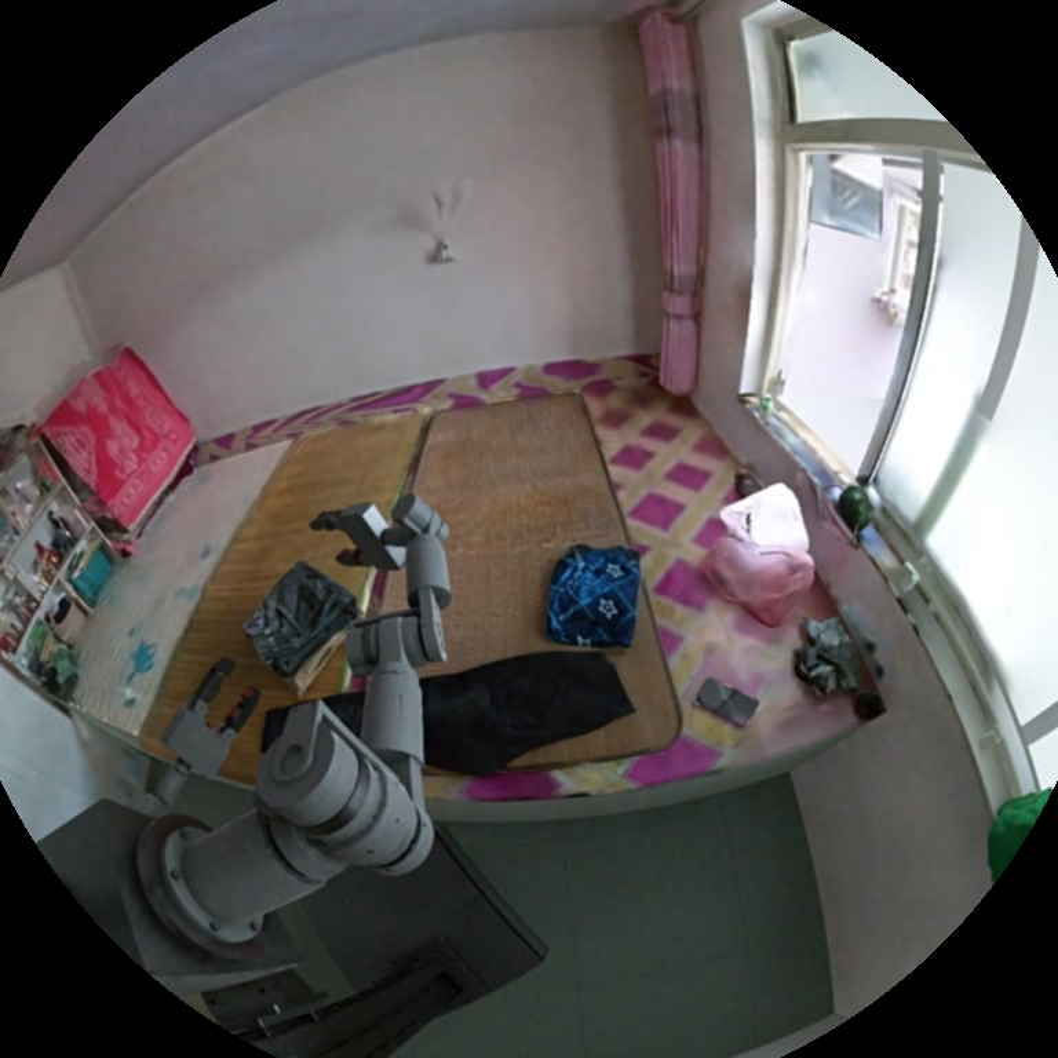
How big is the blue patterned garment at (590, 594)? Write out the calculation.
True size ≈ 23.7 cm
Endpoints: (549, 590), (637, 600)
Size in pixels = √((637 - 549)² + (600 - 590)²) = 89 px
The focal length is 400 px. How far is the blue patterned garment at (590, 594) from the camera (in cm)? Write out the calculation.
Depth = focal length × true size / size in pixels = 400 × 23.7 / 89 = 106.5 cm
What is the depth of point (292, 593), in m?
1.054
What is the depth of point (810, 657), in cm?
80.7
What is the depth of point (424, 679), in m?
0.950
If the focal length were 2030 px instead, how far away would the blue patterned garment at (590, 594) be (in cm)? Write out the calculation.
Depth = focal length × true size / size in pixels = 2030 × 23.7 / 89 = 540.6 cm
